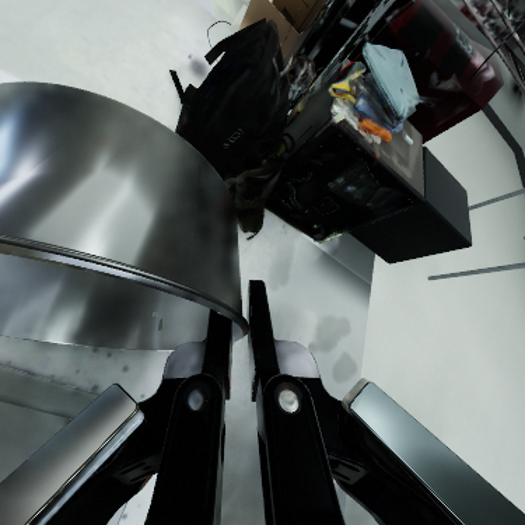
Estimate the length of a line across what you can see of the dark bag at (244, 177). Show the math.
Physical size ≈ 15.9 cm
Edges: (229, 171), (272, 188)
Size in pixels = sqrt((272 - 229)^2 + (188 - 171)^2) = 46 px
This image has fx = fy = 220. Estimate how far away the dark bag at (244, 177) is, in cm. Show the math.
Depth = focal length * physical size / size in pixels = 220 * 15.9 / 46 = 76.0 cm
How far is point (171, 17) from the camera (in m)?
1.027
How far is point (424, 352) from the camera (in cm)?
124.6
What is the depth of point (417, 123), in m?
1.138
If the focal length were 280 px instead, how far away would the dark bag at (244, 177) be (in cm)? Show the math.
Depth = focal length * physical size / size in pixels = 280 * 15.9 / 46 = 96.8 cm
